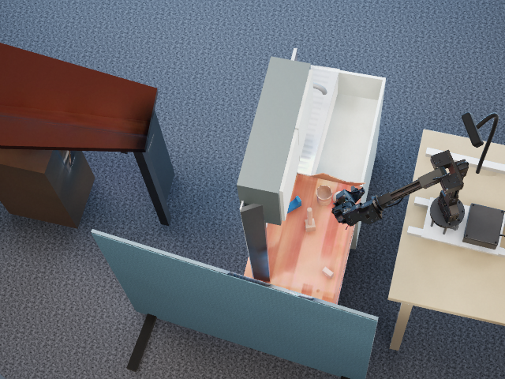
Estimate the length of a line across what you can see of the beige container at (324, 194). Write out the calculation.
Physical size ~ 6.3 cm
Edge pixels: (324, 184), (324, 206)
Apparent size = 206 - 184 = 22 px
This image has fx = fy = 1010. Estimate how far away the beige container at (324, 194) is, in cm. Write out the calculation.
Depth = focal length * physical size / apparent size = 1010 * 6.3 / 22 = 289.2 cm
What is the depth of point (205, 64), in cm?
369.0
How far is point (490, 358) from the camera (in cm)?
321.1
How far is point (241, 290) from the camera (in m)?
2.69
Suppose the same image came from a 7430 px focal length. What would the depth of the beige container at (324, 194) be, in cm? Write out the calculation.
Depth = focal length * physical size / apparent size = 7430 * 6.3 / 22 = 2127.7 cm
